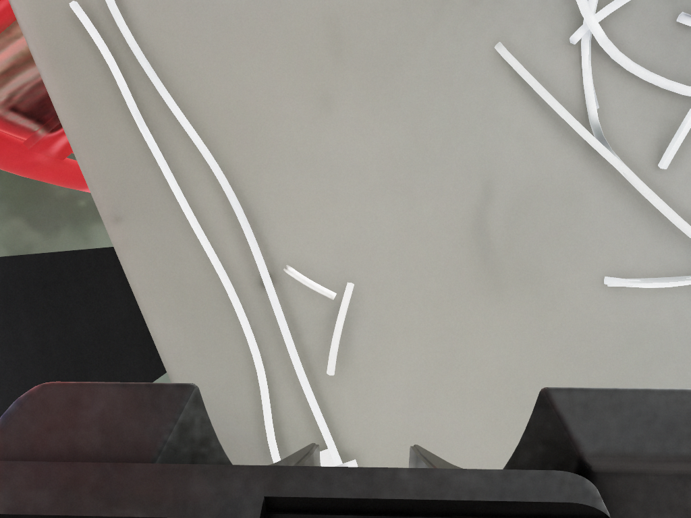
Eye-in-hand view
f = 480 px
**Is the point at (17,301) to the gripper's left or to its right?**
Left

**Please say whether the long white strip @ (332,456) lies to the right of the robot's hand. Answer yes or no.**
No

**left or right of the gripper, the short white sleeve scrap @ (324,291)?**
Left

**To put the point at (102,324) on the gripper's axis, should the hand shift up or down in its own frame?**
Down

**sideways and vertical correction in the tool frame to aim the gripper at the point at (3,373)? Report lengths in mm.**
Left by 228 mm, then down by 77 mm

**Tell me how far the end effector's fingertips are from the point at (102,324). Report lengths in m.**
Approximately 0.339 m

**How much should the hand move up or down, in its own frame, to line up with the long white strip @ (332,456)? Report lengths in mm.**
Down by 85 mm

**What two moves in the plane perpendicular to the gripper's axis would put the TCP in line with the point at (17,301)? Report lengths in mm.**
Left by 237 mm, then down by 49 mm

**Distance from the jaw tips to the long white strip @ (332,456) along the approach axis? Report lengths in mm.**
Approximately 69 mm

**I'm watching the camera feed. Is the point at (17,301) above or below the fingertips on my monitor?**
Above

